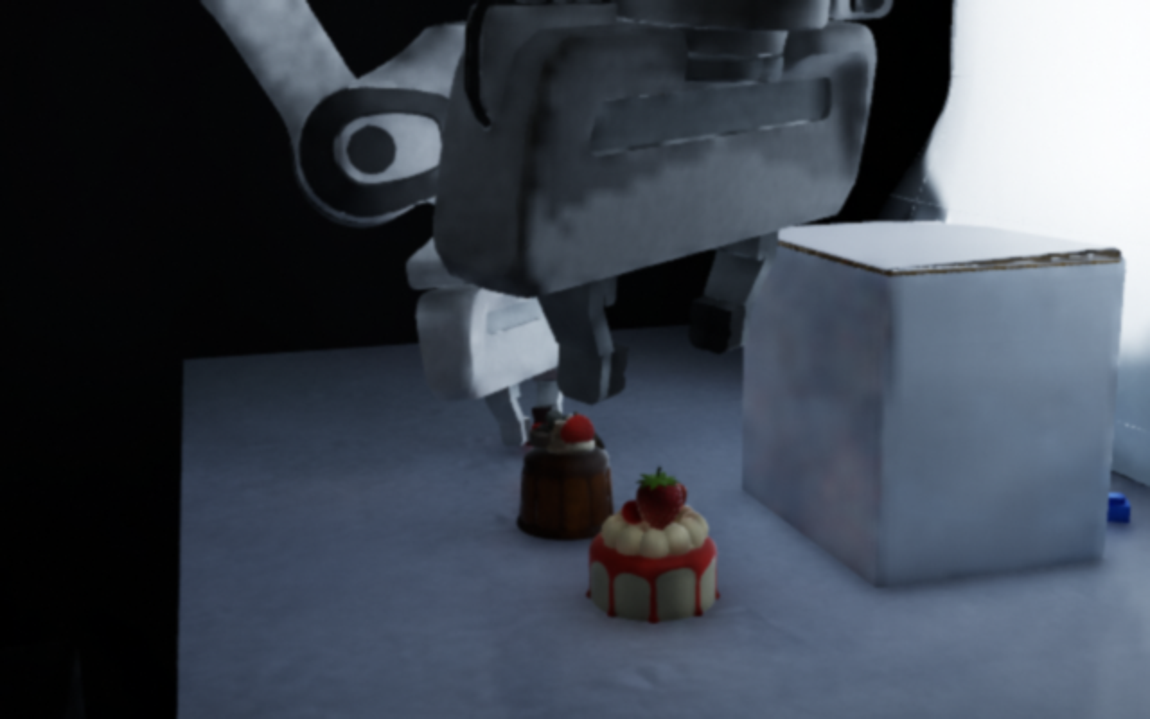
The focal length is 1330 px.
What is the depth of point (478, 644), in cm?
63.8
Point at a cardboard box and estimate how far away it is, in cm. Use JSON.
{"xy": [856, 378], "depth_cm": 70.1}
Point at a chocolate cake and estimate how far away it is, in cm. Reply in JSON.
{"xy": [554, 464], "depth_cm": 77.3}
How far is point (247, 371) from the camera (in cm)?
123.7
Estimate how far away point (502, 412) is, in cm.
94.6
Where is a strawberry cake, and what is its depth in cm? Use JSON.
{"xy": [642, 550], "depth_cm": 66.1}
